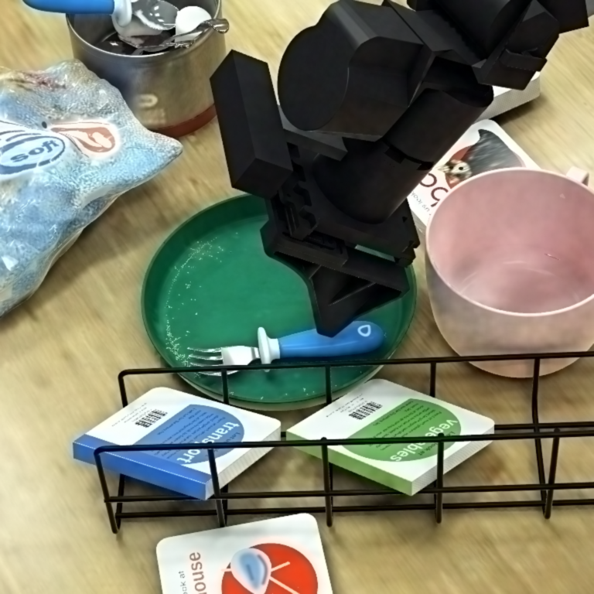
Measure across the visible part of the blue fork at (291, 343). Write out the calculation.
True size ≈ 12.9 cm
Edges: (190, 350), (384, 337)
Size in pixels = √((384 - 190)² + (350 - 337)²) = 194 px
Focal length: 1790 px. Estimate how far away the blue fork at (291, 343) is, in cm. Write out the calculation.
Depth = focal length · true size / size in pixels = 1790 · 12.9 / 194 = 119.0 cm
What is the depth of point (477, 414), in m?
1.125
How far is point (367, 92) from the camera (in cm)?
95.7
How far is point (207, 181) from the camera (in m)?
1.304
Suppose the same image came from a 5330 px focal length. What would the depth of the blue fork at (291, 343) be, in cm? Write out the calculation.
Depth = focal length · true size / size in pixels = 5330 · 12.9 / 194 = 354.4 cm
